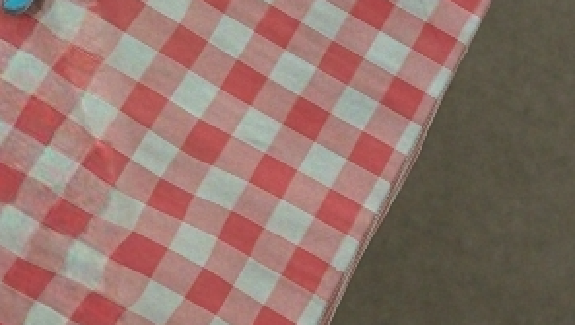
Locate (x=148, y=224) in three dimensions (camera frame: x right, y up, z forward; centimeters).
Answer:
(-11.6, -5.2, 187.1)

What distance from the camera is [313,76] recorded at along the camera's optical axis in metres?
1.943

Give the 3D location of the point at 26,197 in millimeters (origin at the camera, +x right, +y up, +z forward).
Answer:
(-218, -29, 1864)

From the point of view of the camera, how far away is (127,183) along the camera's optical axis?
74.08 inches

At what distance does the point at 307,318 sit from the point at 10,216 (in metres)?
0.261

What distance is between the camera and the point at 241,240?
1.879 meters

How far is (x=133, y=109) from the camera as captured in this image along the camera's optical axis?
75.05 inches

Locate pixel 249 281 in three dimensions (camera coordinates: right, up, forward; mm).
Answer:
(-32, -99, 1867)

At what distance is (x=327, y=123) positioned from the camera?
192.9cm

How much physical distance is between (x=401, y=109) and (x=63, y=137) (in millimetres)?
295

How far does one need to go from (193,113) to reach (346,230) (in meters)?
0.166

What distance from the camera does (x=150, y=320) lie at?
6.043 feet

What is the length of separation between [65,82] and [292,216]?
0.225 m

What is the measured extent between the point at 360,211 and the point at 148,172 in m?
0.184

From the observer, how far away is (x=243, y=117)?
191.9 cm

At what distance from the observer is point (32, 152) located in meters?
1.879

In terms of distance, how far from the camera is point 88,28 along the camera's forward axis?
6.323 ft
